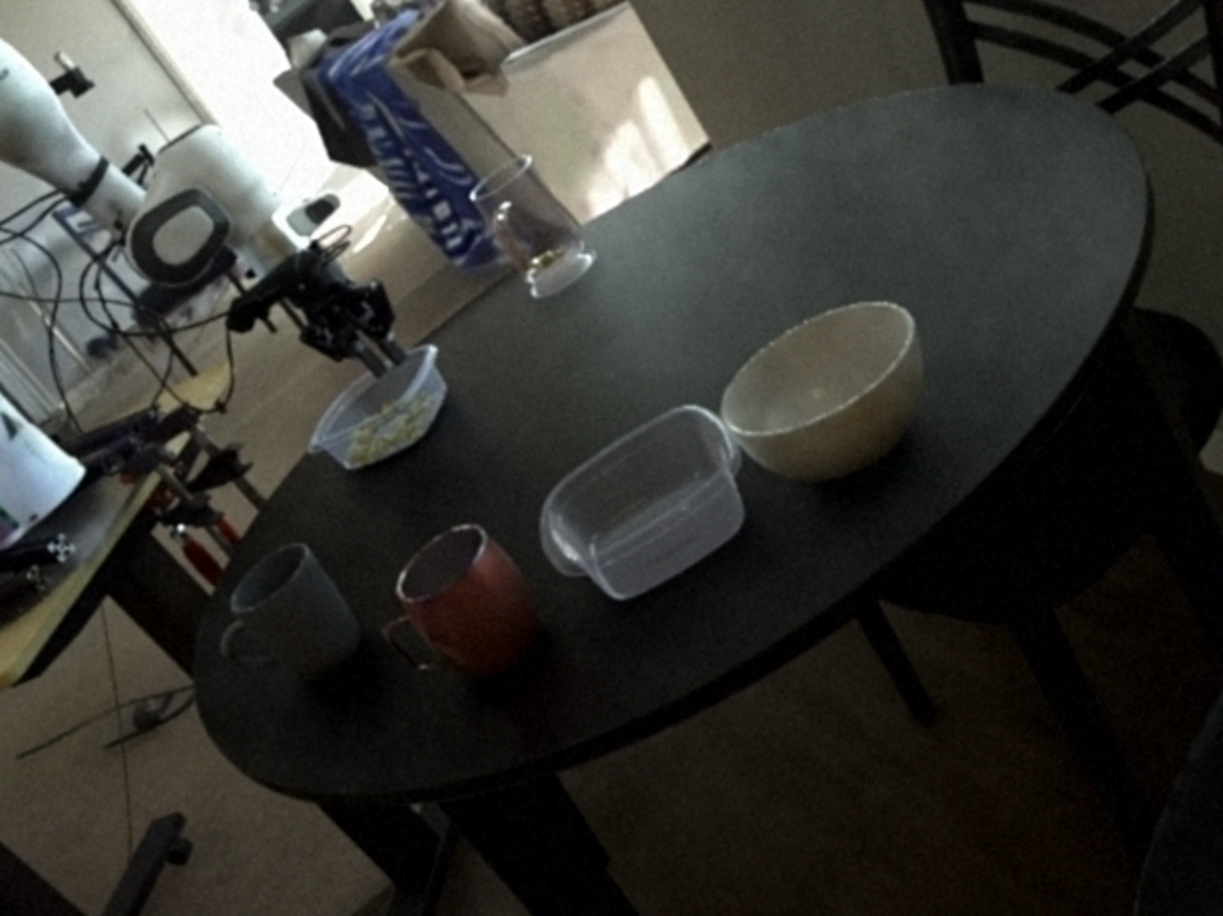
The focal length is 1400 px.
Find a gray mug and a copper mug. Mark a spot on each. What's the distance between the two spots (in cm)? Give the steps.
Gray mug: at (321, 648), depth ≈ 127.3 cm
Copper mug: at (487, 602), depth ≈ 108.8 cm
Difference across the image ≈ 16.2 cm
Depth difference = 127.3 − 108.8 = 18.5 cm
Straight-line distance = √(difference across the image² + depth difference²) = √(16.2² + 18.5²) = 24.6 cm
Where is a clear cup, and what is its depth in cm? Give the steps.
Location: (542, 247)
Opposite edges: (495, 171), (569, 282)
Apparent size = √((569 − 495)² + (282 − 171)²) = 133 px
Physical size ≈ 17.3 cm
Depth = focal length × physical size ÷ apparent size = 1400 × 17.3 ÷ 133 = 182.1 cm
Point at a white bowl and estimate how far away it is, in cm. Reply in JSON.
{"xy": [815, 389], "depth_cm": 114.1}
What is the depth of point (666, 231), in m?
1.70
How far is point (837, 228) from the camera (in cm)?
143.3
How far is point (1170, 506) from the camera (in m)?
1.26
